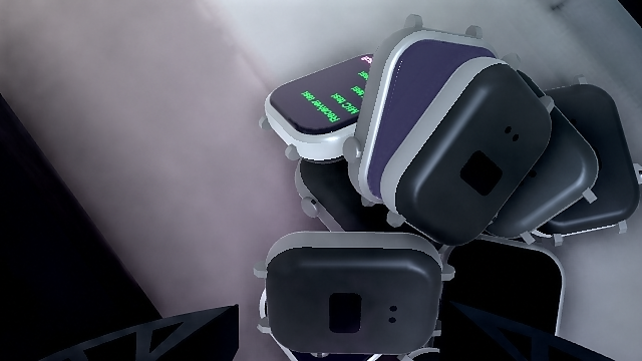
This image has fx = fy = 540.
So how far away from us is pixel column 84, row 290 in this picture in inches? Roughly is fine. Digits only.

6

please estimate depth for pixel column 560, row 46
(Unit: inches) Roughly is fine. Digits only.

7

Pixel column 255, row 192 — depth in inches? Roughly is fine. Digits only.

7

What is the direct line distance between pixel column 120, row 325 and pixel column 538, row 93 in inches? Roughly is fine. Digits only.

5

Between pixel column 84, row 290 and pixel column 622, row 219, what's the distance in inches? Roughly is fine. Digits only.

6

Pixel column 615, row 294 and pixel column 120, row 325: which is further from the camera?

pixel column 615, row 294

